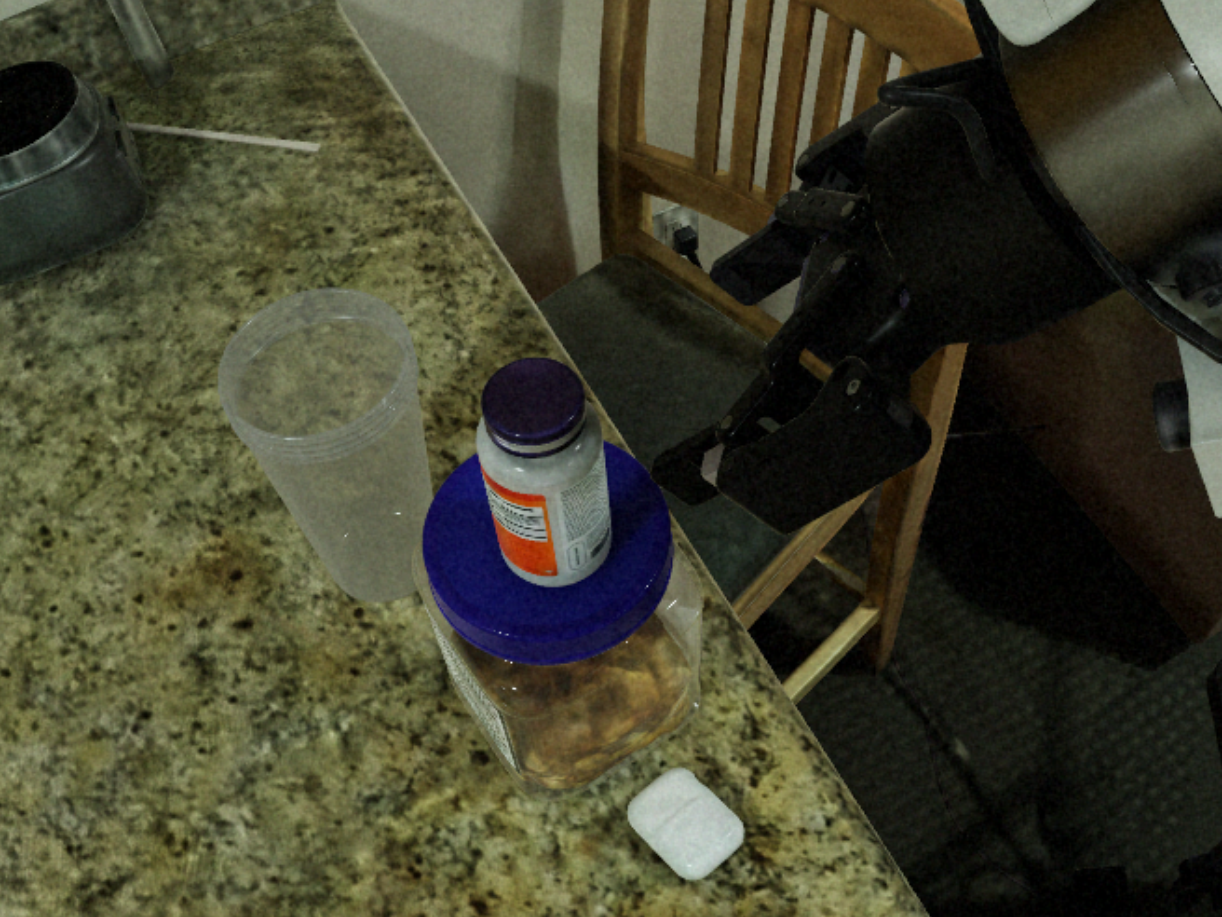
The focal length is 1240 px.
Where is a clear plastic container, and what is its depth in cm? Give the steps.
Location: (341, 416)
Opposite edges: (255, 456), (424, 436)
Size in pixels = sqrt((424 - 255)^2 + (456 - 436)^2) = 170 px
Real size: about 9.2 cm
Distance = focal length * real size / size in pixels = 1240 * 9.2 / 170 = 67.1 cm
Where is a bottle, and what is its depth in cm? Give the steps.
Location: (539, 522)
Opposite edges: (490, 507), (607, 487)
Size in pixels = sqrt((607 - 490)^2 + (507 - 487)^2) = 119 px
Real size: about 4.9 cm
Distance = focal length * real size / size in pixels = 1240 * 4.9 / 119 = 51.1 cm
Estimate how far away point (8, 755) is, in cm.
68.5
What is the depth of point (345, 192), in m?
0.980
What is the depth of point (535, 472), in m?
0.471
